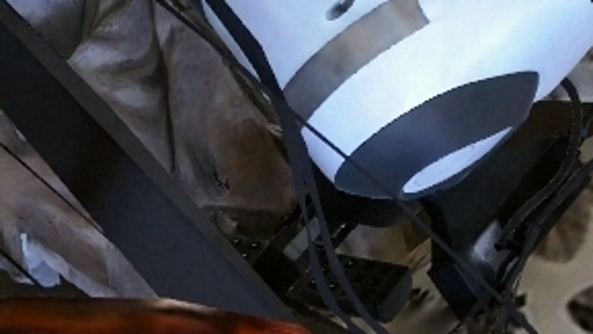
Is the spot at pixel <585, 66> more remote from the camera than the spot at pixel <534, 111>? No
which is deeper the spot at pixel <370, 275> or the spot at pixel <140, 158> The spot at pixel <370, 275>
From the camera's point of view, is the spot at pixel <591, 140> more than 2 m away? No
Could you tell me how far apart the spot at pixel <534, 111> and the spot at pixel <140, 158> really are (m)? Roughly 0.759 m
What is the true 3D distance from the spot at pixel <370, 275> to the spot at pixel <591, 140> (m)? Roughly 0.193 m
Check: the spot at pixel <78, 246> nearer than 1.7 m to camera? Yes
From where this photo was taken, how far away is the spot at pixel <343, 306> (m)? Roughly 0.909 m
